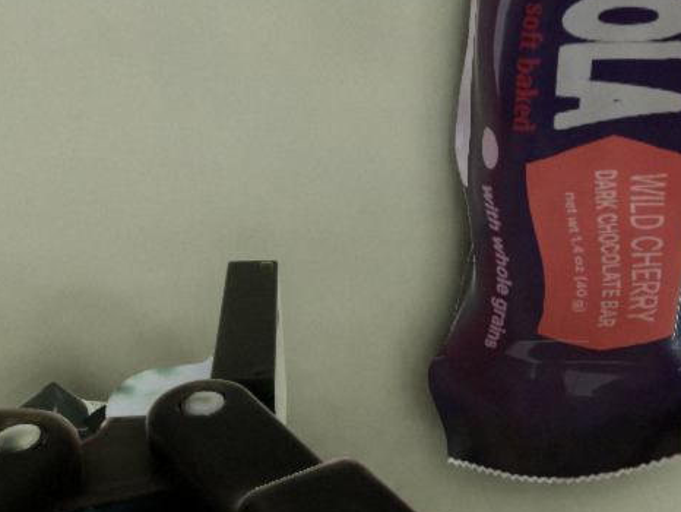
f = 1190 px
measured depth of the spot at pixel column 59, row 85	21.2 centimeters
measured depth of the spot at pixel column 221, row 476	11.0 centimeters
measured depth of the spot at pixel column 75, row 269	22.6 centimeters
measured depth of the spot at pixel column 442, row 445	24.2 centimeters
